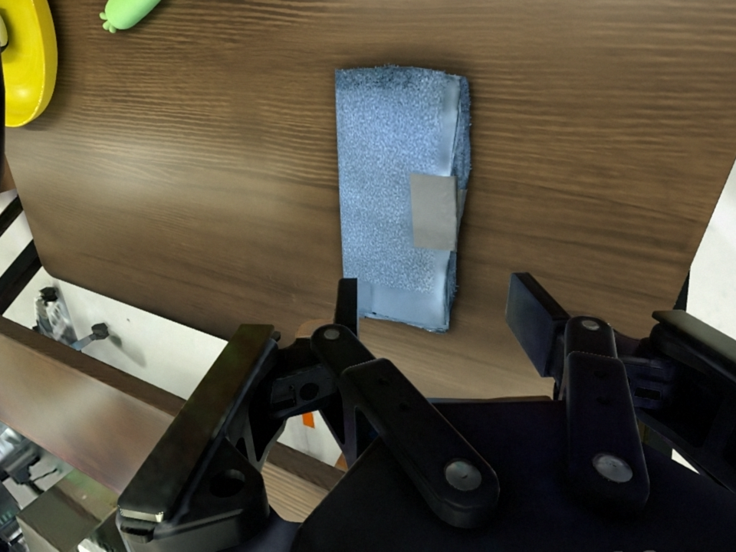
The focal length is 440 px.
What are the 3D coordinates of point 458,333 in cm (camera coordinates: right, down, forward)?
(6.4, 4.1, 31.2)

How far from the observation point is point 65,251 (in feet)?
1.621

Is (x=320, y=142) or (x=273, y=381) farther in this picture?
(x=320, y=142)

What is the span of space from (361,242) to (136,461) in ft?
0.778

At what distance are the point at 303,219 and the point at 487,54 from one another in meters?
0.166

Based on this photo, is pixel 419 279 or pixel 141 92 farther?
pixel 141 92

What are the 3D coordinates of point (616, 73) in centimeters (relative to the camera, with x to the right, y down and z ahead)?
(12.1, -9.8, 21.6)

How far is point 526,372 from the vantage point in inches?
11.87

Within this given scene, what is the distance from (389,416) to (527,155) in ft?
0.673

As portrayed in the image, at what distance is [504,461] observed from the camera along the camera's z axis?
8.4 cm

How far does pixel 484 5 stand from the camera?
0.227 m

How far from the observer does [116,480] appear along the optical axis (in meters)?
0.362

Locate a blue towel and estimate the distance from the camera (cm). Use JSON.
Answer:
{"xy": [412, 136], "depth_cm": 25.4}

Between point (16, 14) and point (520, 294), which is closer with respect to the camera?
point (520, 294)

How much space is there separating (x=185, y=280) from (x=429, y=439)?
0.389 metres

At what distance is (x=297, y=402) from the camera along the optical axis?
0.396 ft

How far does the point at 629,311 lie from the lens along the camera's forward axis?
0.843 ft

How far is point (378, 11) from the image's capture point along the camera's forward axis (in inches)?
9.84
